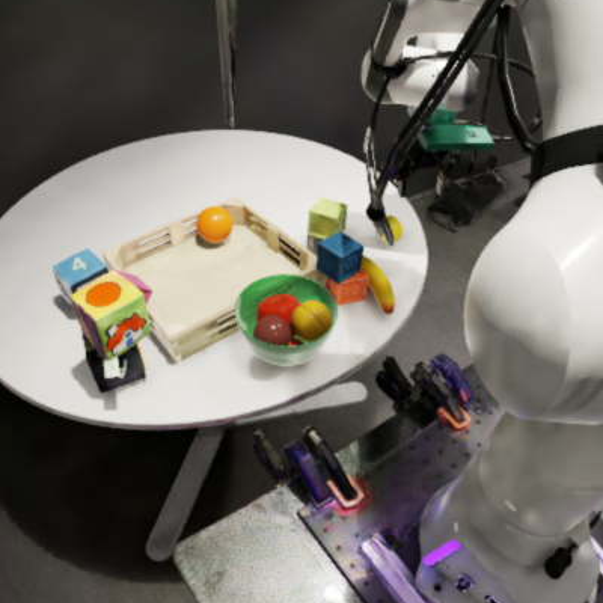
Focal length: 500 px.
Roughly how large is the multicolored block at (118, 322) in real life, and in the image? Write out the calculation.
Actual span ≈ 10.4 cm
Edges: (94, 282), (132, 345)
Span in the image = √((132 − 94)² + (345 − 282)²) = 74 px
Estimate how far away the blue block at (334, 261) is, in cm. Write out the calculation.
Actual span ≈ 7.5 cm
Edges: (326, 275), (351, 238)
Span in the image = √((351 − 326)² + (275 − 238)²) = 45 px
Distance from the camera = focal length × actual span / span in the image = 500 × 7.5 / 45 = 83.3 cm
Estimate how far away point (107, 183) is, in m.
1.168
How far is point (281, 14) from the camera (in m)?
1.349
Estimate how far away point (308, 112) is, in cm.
169.6
